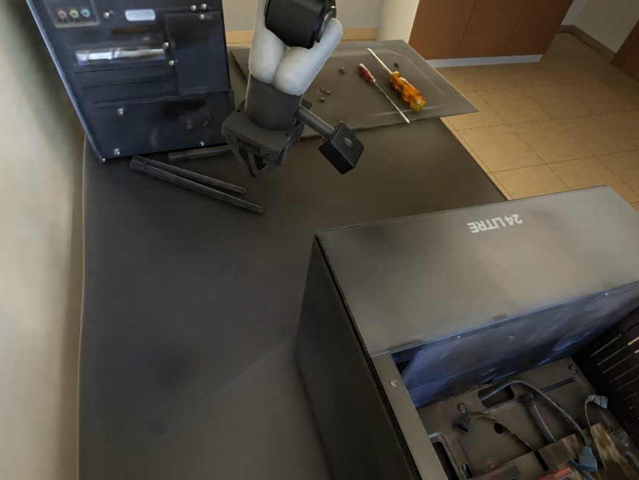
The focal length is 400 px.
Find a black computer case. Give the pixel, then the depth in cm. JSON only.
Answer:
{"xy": [543, 306], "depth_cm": 28.5}

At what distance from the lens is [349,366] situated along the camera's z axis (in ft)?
0.892

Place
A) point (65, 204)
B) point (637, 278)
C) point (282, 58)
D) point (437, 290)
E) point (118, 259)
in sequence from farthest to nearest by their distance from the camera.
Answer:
point (65, 204) → point (118, 259) → point (282, 58) → point (637, 278) → point (437, 290)

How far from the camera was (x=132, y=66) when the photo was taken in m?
0.516

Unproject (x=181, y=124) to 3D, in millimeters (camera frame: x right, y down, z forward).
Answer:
(-200, -169, 598)

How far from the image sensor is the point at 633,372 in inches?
15.80

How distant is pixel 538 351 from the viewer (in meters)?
0.389

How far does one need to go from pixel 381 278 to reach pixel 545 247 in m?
0.151

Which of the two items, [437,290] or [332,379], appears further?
[332,379]

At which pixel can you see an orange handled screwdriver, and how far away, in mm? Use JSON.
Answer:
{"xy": [413, 100], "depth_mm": 756}

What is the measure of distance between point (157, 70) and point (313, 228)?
285 mm

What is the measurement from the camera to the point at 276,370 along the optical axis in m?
0.435

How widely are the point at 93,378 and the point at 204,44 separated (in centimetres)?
40.7

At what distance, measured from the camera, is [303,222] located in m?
0.573

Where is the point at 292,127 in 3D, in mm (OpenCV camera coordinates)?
(-29, -123, 444)

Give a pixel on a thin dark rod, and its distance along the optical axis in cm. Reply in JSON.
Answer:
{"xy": [186, 181], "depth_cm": 58.7}

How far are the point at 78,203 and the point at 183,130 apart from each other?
0.203 m

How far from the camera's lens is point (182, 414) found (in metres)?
0.399

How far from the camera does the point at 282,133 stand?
43.3cm

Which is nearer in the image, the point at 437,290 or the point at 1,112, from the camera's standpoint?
the point at 437,290
